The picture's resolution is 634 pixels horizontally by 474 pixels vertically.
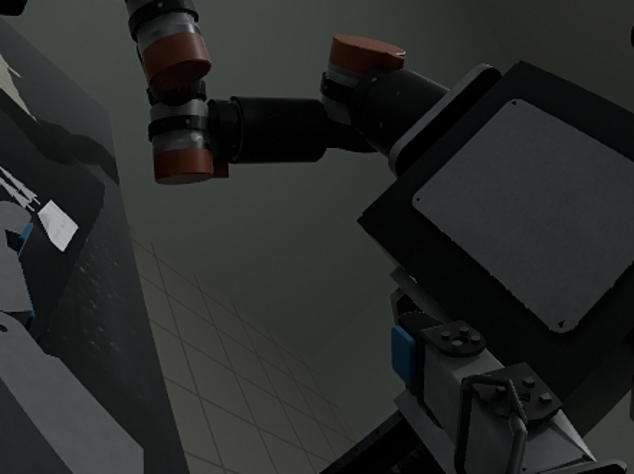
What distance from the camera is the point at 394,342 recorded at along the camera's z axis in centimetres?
21.8

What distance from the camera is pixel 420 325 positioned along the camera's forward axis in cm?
21.4

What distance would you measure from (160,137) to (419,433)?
1.773 feet

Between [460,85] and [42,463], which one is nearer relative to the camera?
[42,463]

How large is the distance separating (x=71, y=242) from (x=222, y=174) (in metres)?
0.42

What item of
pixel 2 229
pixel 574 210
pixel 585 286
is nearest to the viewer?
pixel 2 229

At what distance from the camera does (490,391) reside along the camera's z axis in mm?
150

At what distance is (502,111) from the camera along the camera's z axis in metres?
0.55

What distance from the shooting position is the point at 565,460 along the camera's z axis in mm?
121

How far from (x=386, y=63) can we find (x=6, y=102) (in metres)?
0.54

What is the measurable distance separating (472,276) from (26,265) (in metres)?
0.37

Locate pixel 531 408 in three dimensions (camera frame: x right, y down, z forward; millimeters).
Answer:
(63, 49, 139)

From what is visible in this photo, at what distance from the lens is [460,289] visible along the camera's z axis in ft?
1.56

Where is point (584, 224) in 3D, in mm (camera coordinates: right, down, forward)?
(240, -11, 432)

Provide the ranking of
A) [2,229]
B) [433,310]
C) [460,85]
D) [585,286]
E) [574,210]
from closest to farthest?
[2,229] → [585,286] → [574,210] → [433,310] → [460,85]

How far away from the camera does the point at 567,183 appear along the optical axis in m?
0.46

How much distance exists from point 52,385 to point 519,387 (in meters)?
0.13

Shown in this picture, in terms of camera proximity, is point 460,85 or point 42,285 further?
point 460,85

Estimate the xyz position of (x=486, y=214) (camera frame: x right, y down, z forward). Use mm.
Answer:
(165, -22, 495)

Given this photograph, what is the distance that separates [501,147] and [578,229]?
0.13 m

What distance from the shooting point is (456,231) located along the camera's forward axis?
0.50 m

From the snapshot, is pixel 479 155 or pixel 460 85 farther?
pixel 460 85

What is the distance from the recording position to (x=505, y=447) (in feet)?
0.43
